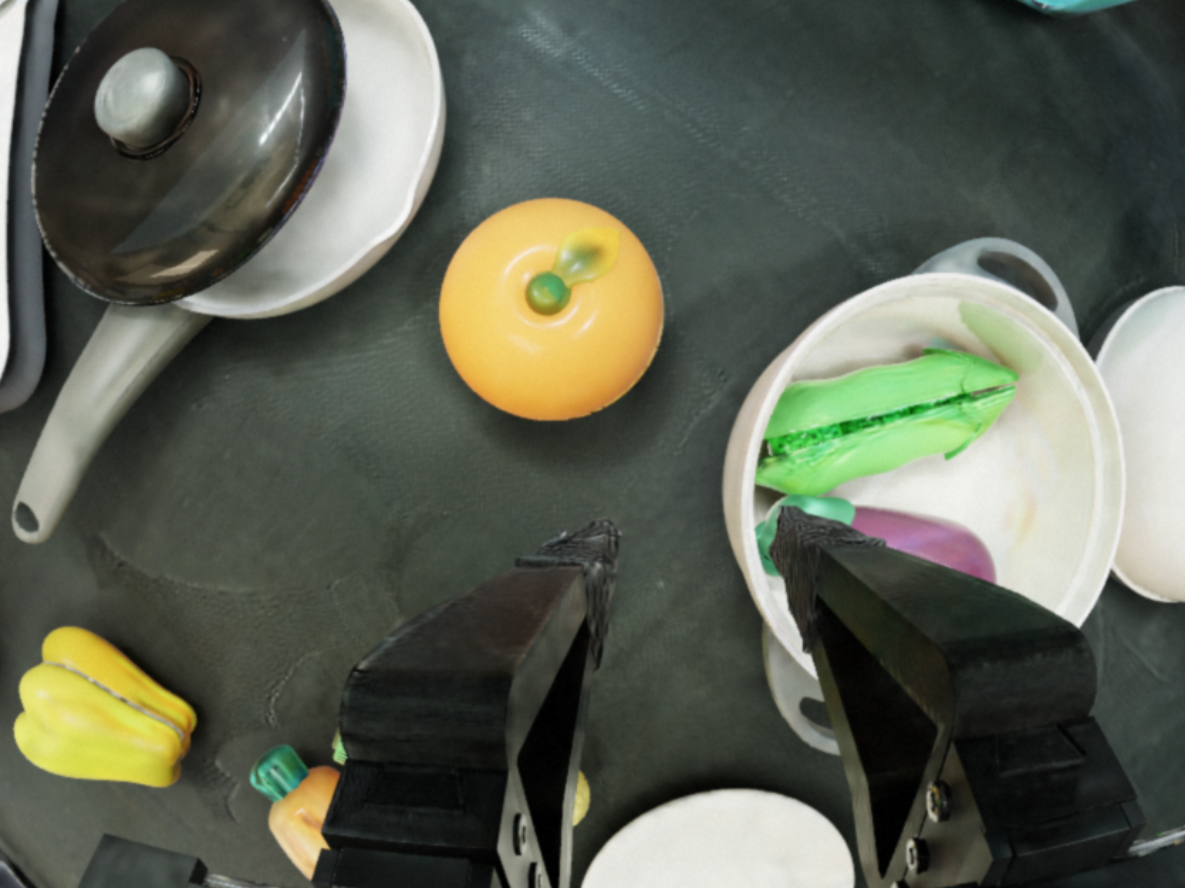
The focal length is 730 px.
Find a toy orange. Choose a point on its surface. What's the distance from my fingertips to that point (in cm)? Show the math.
Where the fingertips would meet: at (695, 528), depth ≈ 15.0 cm
Toy orange: at (580, 336), depth ≈ 16.5 cm
Ahead = object depth − fingertip depth = 16.5 − 15.0 = 1.5 cm
Right of the fingertips ≈ -2.6 cm
Down from the fingertips ≈ -4.3 cm
Straight-line distance = √(ahead² + right² + down²) = √(1.5² + (-2.6)² + (-4.3)²) = 5.2 cm
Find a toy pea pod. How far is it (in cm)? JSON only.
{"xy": [841, 391], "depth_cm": 20.4}
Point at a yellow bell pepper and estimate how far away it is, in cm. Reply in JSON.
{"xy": [122, 679], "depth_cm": 17.7}
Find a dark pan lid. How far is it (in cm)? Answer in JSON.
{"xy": [152, 110], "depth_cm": 13.9}
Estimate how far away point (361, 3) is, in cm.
18.5
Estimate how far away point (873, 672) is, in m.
0.117
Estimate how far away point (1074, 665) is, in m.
0.072
